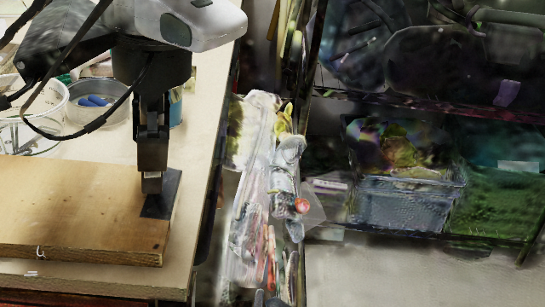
The camera is separated from the spot at pixel (x=11, y=266) by 0.51 meters.
Out of the spot at pixel (x=359, y=18) and the spot at pixel (x=484, y=196), closest to the camera is the spot at pixel (x=359, y=18).
Looking at the spot at pixel (x=111, y=224) and the spot at pixel (x=387, y=91), the camera sits closer to the spot at pixel (x=111, y=224).
The depth of the spot at pixel (x=78, y=305) is 0.52 meters.
The range from the camera to the spot at pixel (x=359, y=247) is 1.94 meters.
